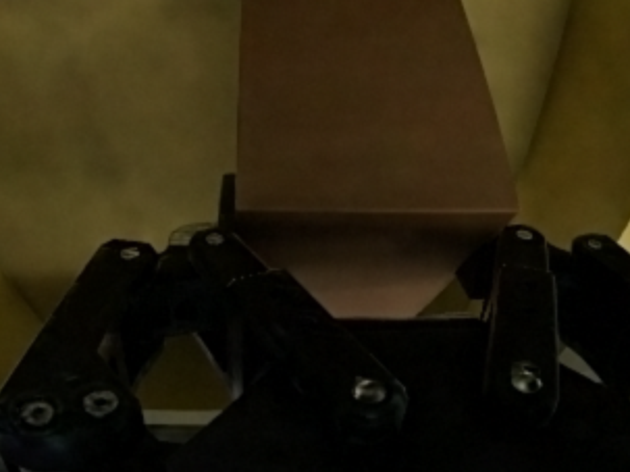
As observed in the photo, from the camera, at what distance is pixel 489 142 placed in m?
0.131

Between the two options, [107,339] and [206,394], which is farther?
[206,394]

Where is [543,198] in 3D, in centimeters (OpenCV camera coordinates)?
(11.0, -1.6, 25.2)

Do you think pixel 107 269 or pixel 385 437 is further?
pixel 107 269

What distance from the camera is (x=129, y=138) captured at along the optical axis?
23.9cm

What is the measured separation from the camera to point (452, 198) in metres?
0.123

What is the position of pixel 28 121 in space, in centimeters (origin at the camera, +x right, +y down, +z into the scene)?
(-13.0, -5.0, 22.5)

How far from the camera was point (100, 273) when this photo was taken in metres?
0.107

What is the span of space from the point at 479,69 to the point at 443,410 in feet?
0.310

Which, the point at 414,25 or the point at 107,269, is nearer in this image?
the point at 107,269

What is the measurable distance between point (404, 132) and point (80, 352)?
86 mm

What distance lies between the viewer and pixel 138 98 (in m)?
0.222

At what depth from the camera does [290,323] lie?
0.092 m

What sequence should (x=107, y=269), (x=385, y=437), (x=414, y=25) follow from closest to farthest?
1. (x=385, y=437)
2. (x=107, y=269)
3. (x=414, y=25)

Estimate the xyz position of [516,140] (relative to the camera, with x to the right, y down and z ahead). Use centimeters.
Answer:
(10.0, -4.5, 25.9)

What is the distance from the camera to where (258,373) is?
0.109 m

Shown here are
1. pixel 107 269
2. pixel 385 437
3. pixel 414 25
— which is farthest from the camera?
pixel 414 25

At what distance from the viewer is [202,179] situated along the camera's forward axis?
26.4cm

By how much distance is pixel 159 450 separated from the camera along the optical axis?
8.0cm

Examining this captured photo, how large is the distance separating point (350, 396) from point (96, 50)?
0.181 metres

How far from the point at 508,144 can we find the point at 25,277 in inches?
11.72

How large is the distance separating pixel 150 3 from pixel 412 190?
12.9 cm

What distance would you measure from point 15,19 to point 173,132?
8.6cm
